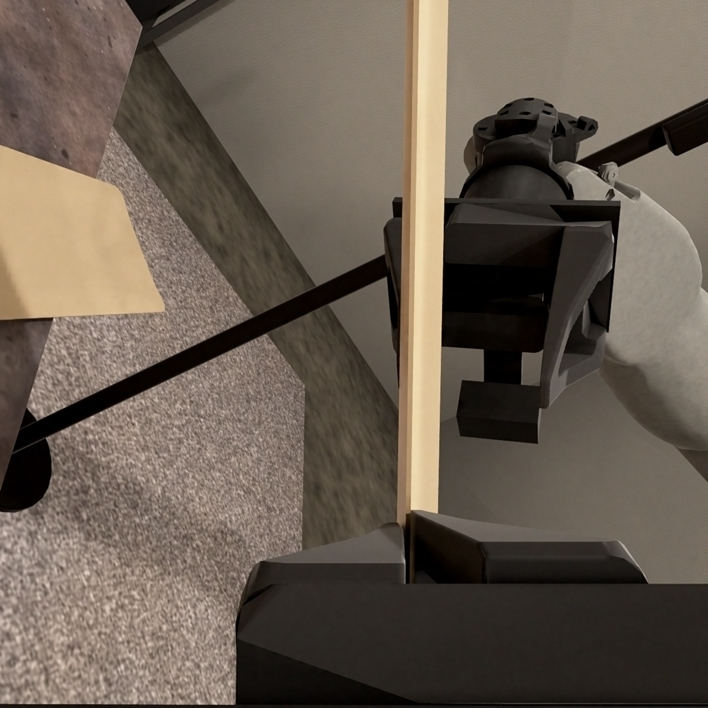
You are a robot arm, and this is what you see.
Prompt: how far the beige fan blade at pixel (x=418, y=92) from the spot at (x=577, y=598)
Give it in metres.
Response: Roughly 0.141 metres.

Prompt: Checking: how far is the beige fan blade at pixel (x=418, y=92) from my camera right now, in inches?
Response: Its depth is about 7.8 inches.

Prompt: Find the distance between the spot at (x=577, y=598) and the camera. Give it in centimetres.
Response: It's roughly 9.2 centimetres from the lens.

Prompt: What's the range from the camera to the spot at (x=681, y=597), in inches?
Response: Looks like 3.6 inches.

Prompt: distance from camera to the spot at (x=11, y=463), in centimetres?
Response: That's 133.8 centimetres.

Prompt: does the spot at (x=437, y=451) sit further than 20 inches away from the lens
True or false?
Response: false

